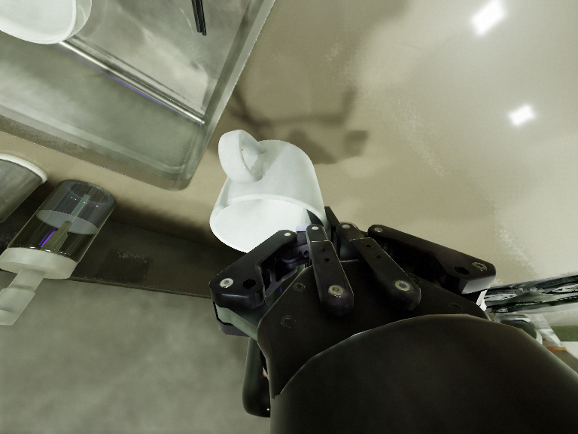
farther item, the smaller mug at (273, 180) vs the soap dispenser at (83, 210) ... The soap dispenser.
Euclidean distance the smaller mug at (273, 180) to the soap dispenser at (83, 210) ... 28.1 centimetres.
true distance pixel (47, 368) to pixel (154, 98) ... 42.1 centimetres.
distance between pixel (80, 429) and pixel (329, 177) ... 45.4 centimetres.
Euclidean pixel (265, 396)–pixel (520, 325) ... 167.4 centimetres.
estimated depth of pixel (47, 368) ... 26.0 centimetres.
